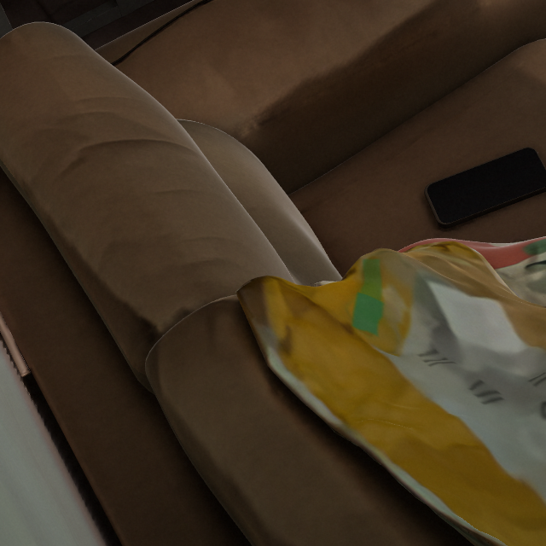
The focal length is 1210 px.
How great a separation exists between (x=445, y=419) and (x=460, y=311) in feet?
0.400

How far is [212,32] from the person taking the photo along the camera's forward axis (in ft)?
4.978

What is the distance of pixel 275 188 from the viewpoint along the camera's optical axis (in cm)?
143.6

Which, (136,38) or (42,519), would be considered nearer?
(42,519)

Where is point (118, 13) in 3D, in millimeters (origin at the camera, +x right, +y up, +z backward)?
(-320, 538, -2513)

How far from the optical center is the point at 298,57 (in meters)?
1.505

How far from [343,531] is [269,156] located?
784 mm

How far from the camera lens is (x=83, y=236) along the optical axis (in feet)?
3.480

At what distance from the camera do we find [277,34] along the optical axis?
4.961 ft

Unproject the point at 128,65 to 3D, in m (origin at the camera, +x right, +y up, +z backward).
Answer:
(-0.179, 0.257, -1.504)

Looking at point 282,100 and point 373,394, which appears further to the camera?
point 282,100

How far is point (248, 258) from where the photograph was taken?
1.054 m

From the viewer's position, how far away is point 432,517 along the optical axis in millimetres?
848

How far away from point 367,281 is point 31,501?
43.8cm

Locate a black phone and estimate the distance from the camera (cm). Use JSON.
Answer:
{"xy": [502, 188], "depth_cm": 150.1}

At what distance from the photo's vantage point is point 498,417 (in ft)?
2.949

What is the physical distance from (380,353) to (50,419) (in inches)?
15.92

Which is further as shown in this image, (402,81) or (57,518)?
(402,81)
